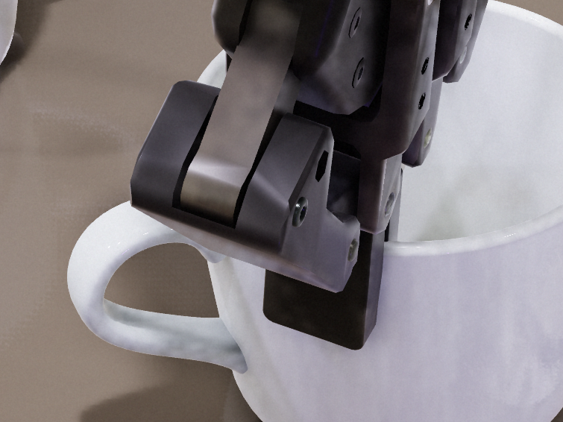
Input: What is the true 3D distance from the point at (259, 411) to the point at (492, 275)?
Output: 2.9 in
Input: Estimate the camera's range to the point at (492, 275).
Output: 20.6 in
Input: What's the z-distance of the point at (508, 107) from the camera?
Output: 23.2 in
Input: Please tell me the depth of the point at (456, 335) as seen from the camera.
Output: 20.9 in
Input: Straight-line distance, the point at (172, 124) to the point at (230, 335)?
Output: 5.4 in
Input: How far does the point at (230, 335) lie from the point of view of this shot?
Output: 22.2 in
Input: How far is the point at (196, 100) away from the point at (508, 107)?
Output: 6.5 in
Input: Which is the far one, the point at (196, 100) or the point at (259, 411)?
Output: the point at (259, 411)
